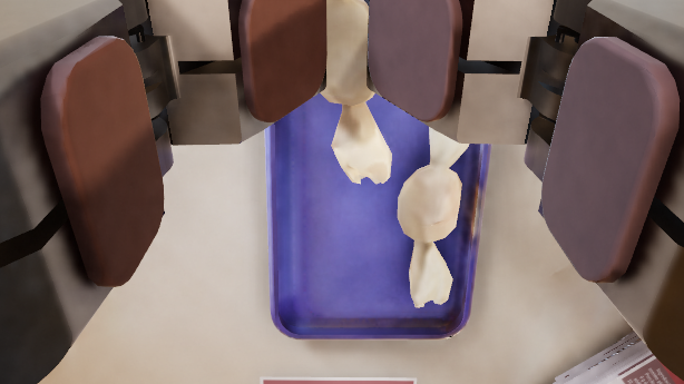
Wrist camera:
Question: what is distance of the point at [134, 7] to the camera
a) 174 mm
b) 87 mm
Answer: b) 87 mm

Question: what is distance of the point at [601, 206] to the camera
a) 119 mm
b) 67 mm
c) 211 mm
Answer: b) 67 mm

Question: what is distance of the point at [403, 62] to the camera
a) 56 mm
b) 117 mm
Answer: b) 117 mm

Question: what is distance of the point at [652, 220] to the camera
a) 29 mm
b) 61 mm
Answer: b) 61 mm

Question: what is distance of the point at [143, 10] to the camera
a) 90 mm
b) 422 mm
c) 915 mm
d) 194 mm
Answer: a) 90 mm

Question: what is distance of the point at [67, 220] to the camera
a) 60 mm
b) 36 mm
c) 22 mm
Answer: a) 60 mm

